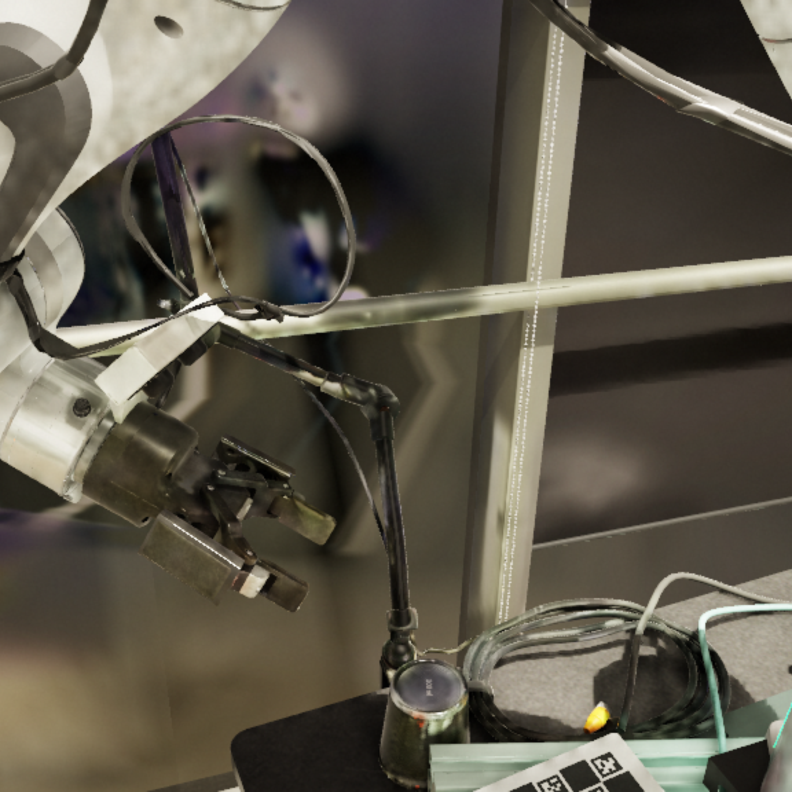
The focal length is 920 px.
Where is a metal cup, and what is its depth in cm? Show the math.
Pixel: (413, 704)
Opposite edges: (385, 716), (468, 733)
Span in pixels = sqrt((468 - 385)^2 + (733 - 716)^2) = 85 px
Actual span: about 6.2 cm
Distance from the camera = focal length * actual span / span in pixels = 920 * 6.2 / 85 = 67.1 cm
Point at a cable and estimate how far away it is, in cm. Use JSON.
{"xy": [718, 725], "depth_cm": 64.9}
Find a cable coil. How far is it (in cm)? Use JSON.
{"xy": [486, 651], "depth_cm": 77.3}
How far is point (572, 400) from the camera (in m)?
1.426
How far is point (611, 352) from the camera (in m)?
1.410
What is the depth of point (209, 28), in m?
0.385
